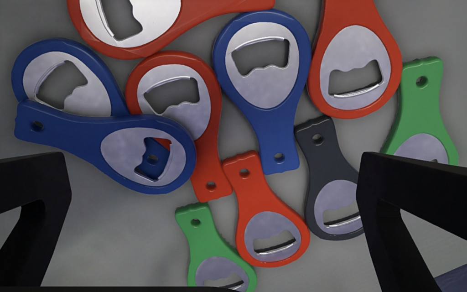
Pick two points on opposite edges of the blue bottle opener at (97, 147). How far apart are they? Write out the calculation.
Real size ≈ 9.3 cm
Edges: (17, 138), (196, 159)
Apparent size = √((196 − 17)² + (159 − 138)²) = 180 px
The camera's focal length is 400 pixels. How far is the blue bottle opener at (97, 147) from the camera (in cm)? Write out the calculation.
Depth = focal length × real size ÷ apparent size = 400 × 9.3 ÷ 180 = 20.7 cm
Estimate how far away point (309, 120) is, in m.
0.222
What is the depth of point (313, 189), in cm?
24.2
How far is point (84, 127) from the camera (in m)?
0.205
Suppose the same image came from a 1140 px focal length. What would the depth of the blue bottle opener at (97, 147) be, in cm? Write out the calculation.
Depth = focal length × real size ÷ apparent size = 1140 × 9.3 ÷ 180 = 58.9 cm
